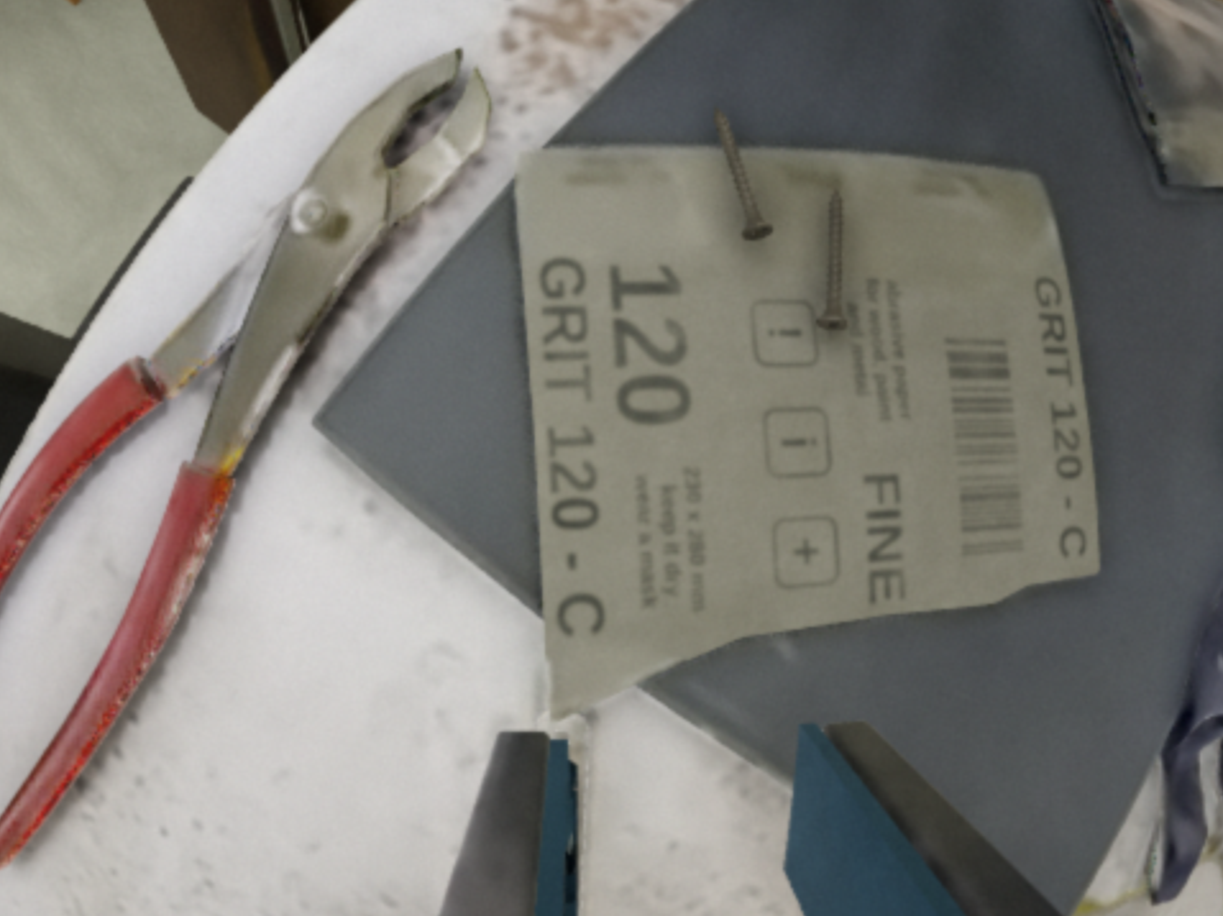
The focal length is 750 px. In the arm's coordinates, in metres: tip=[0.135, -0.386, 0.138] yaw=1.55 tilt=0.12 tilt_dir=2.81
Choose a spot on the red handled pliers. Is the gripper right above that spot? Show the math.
Red handled pliers: pixel (339, 226)
Going straight down, the gripper lands at: (621, 670)
Offset right in the image: about -0.065 m
Offset up in the image: about 0.101 m
Image right, in the arm's axes = (cos(yaw), sin(yaw)) = (cos(1.55), sin(1.55)) = (0.021, 1.000)
Image up, in the arm's axes = (-sin(yaw), cos(yaw)) = (-1.000, 0.021)
Move = offset right * image right + offset up * image up = -0.065 * (0.021, 1.000) + 0.101 * (-1.000, 0.021) = (-0.102, -0.063) m
Goal = tip + move = (0.135, -0.386) + (-0.102, -0.063) = (0.033, -0.449) m
Distance to move = sqrt((-0.102)^2 + (-0.063)^2) = 0.120 m
Lined up (within 0.02 m)? 0.120 >= 0.02, so no
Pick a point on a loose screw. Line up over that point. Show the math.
Loose screw: pixel (832, 295)
Going straight down, the gripper lands at: (621, 670)
Offset right in the image: about 0.049 m
Offset up in the image: about 0.085 m
Image right, in the arm's axes = (cos(yaw), sin(yaw)) = (cos(1.55), sin(1.55)) = (0.021, 1.000)
Image up, in the arm's axes = (-sin(yaw), cos(yaw)) = (-1.000, 0.021)
Move = offset right * image right + offset up * image up = 0.049 * (0.021, 1.000) + 0.085 * (-1.000, 0.021) = (-0.084, 0.051) m
Goal = tip + move = (0.135, -0.386) + (-0.084, 0.051) = (0.051, -0.335) m
Distance to move = sqrt((-0.084)^2 + 0.051^2) = 0.098 m
Lined up before moving (within 0.02 m)? 0.098 >= 0.02, so no
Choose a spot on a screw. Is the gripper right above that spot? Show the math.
Screw: pixel (758, 231)
Going straight down, the gripper lands at: (621, 670)
Offset right in the image: about 0.033 m
Offset up in the image: about 0.101 m
Image right, in the arm's axes = (cos(yaw), sin(yaw)) = (cos(1.55), sin(1.55)) = (0.021, 1.000)
Image up, in the arm's axes = (-sin(yaw), cos(yaw)) = (-1.000, 0.021)
Move = offset right * image right + offset up * image up = 0.033 * (0.021, 1.000) + 0.101 * (-1.000, 0.021) = (-0.100, 0.035) m
Goal = tip + move = (0.135, -0.386) + (-0.100, 0.035) = (0.035, -0.351) m
Distance to move = sqrt((-0.100)^2 + 0.035^2) = 0.106 m
Lined up (within 0.02 m)? 0.106 >= 0.02, so no
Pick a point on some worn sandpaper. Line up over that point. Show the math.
Worn sandpaper: pixel (1203, 65)
Going straight down, the gripper lands at: (621, 670)
Offset right in the image: about 0.204 m
Offset up in the image: about 0.188 m
Image right, in the arm's axes = (cos(yaw), sin(yaw)) = (cos(1.55), sin(1.55)) = (0.021, 1.000)
Image up, in the arm's axes = (-sin(yaw), cos(yaw)) = (-1.000, 0.021)
Move = offset right * image right + offset up * image up = 0.204 * (0.021, 1.000) + 0.188 * (-1.000, 0.021) = (-0.184, 0.208) m
Goal = tip + move = (0.135, -0.386) + (-0.184, 0.208) = (-0.049, -0.178) m
Distance to move = sqrt((-0.184)^2 + 0.208^2) = 0.278 m
Lined up before moving (within 0.02 m)? 0.278 >= 0.02, so no
